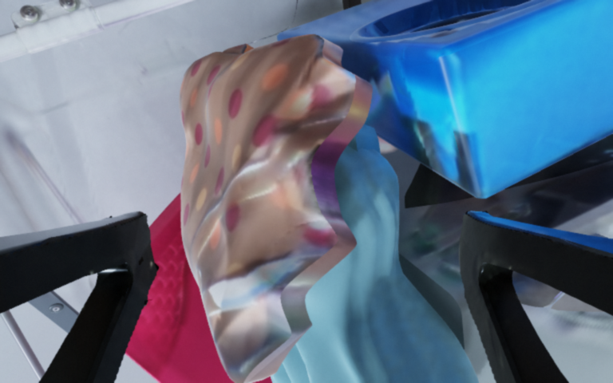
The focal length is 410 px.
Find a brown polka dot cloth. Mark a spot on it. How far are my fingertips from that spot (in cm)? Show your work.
Where the fingertips would meet: pixel (305, 237), depth ≈ 9.8 cm
Brown polka dot cloth: pixel (298, 132), depth ≈ 13.1 cm
Ahead = object depth - fingertip depth = 13.1 - 9.8 = 3.3 cm
Right of the fingertips ≈ -0.2 cm
Down from the fingertips ≈ -3.0 cm
Straight-line distance = sqrt(ahead^2 + right^2 + down^2) = sqrt(3.3^2 + (-0.2)^2 + (-3.0)^2) = 4.5 cm
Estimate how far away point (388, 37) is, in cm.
17.6
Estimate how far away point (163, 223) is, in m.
0.324
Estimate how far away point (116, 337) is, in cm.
8.0
